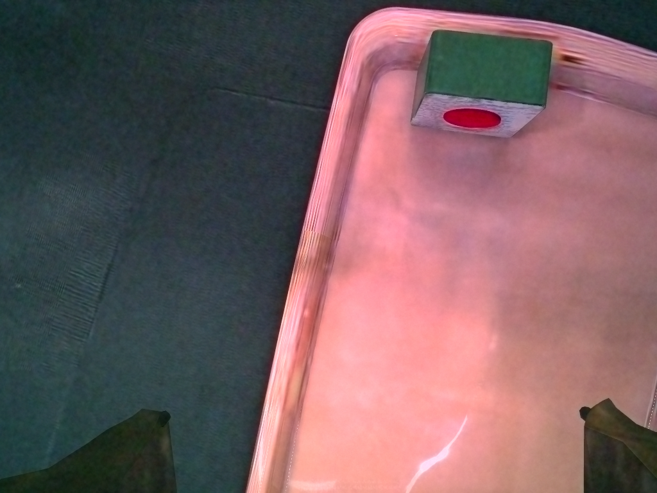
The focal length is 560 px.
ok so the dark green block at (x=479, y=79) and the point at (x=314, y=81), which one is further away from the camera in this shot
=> The point at (x=314, y=81).
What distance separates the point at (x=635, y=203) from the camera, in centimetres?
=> 20.8 centimetres.
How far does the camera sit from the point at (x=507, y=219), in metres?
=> 0.208 metres.
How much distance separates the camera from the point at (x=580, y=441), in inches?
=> 8.1 inches.
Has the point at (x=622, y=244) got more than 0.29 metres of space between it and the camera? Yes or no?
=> No.
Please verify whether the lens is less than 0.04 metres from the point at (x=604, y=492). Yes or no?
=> No.
